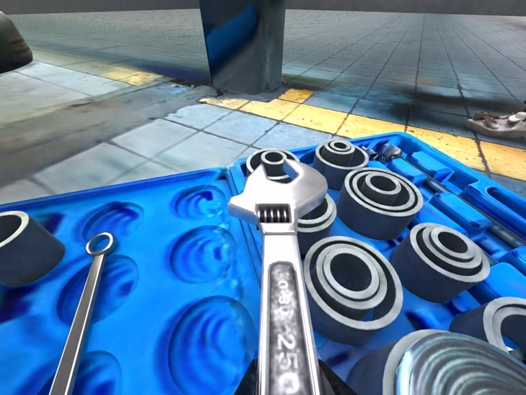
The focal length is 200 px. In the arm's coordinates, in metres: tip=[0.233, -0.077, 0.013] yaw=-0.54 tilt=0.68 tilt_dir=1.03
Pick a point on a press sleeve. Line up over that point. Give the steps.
Press sleeve: pixel (383, 226)
Spot straight below the gripper: (274, 385)
Gap right in the picture ≈ 0.131 m
Gap up in the picture ≈ 0.134 m
Picture right, in the arm's axes = (cos(yaw), sin(yaw)) = (cos(-0.54), sin(-0.54)) = (0.858, -0.514)
Picture up, in the arm's axes = (-sin(yaw), cos(yaw)) = (0.514, 0.858)
Move = gap right × picture right + gap up × picture up = 0.131 × (0.858, -0.514) + 0.134 × (0.514, 0.858) = (0.181, 0.048) m
New position = tip + move = (0.233, -0.077) + (0.181, 0.048) = (0.414, -0.029) m
Distance to move = √(0.181² + 0.048²) = 0.187 m
Lined up before the move (within 0.02 m)? 0.187 ≥ 0.02, so no
